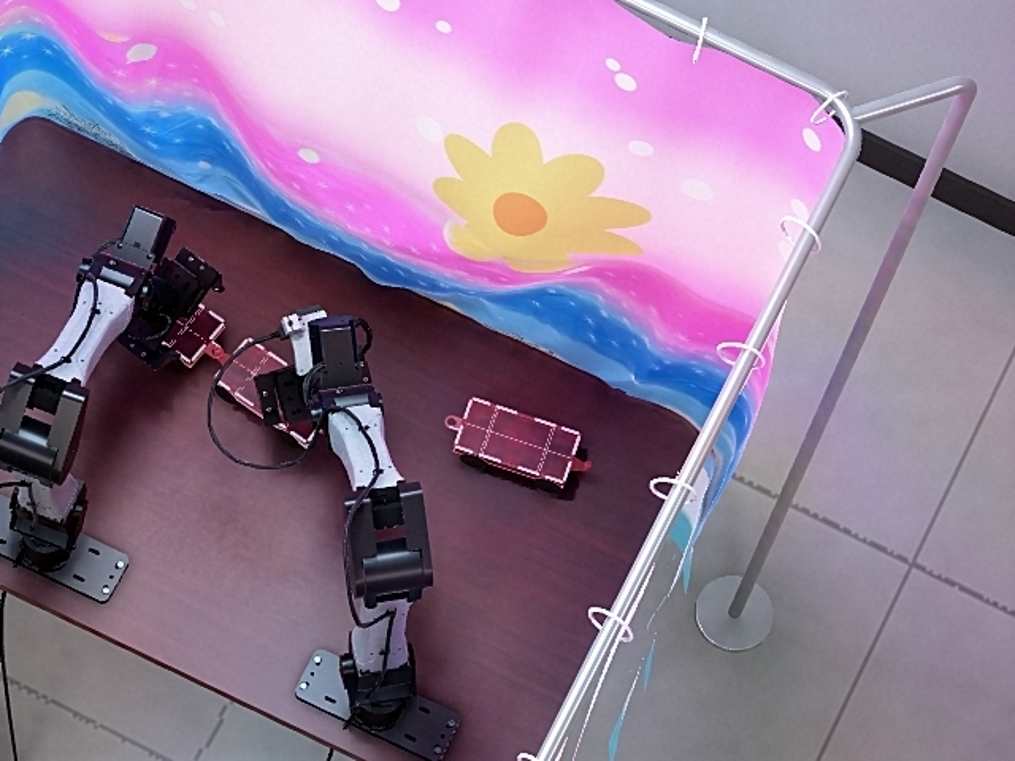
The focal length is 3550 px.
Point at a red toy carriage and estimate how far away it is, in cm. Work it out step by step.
Pixel: (511, 439)
Opposite edges: (444, 422), (589, 470)
Apparent size = sqrt((589 - 444)^2 + (470 - 422)^2) = 153 px
Actual size ≈ 19.5 cm
Distance from the camera = focal length * actual size / apparent size = 3550 * 19.5 / 153 = 452.5 cm
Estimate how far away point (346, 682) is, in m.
4.304
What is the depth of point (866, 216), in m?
5.597
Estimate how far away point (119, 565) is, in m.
4.446
